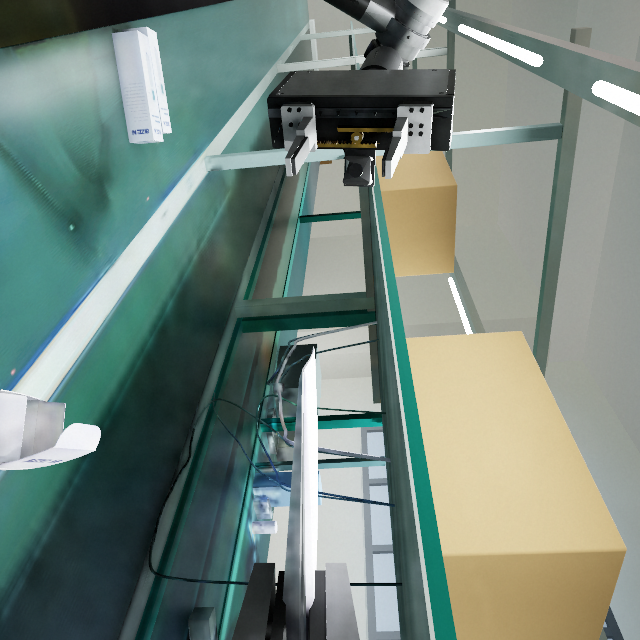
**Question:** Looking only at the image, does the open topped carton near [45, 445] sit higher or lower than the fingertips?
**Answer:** Higher

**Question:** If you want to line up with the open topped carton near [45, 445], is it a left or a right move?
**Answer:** Left

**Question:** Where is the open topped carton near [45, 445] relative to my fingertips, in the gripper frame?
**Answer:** Left 6.8 in, then down 2.5 in, then forward 9.5 in

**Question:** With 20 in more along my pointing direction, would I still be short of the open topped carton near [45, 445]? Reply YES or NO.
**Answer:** NO

